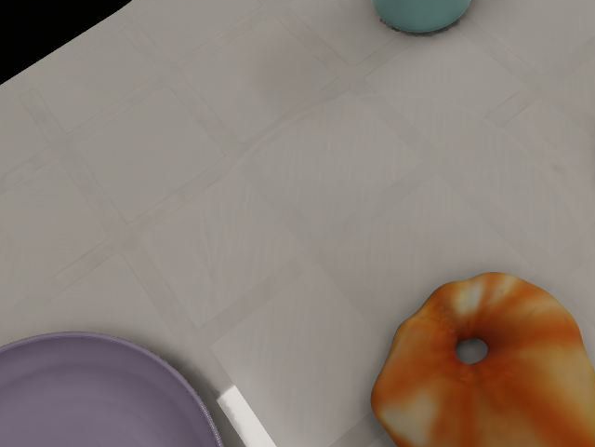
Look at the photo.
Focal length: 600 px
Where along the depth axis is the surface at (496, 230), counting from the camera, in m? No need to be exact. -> 0.34 m.
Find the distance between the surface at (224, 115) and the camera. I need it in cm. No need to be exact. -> 41 cm.
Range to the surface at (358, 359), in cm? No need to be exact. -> 32 cm.
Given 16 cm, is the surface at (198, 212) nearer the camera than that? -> No.
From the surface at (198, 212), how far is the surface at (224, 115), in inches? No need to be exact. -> 3 in.
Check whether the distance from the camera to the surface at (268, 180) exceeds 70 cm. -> No.
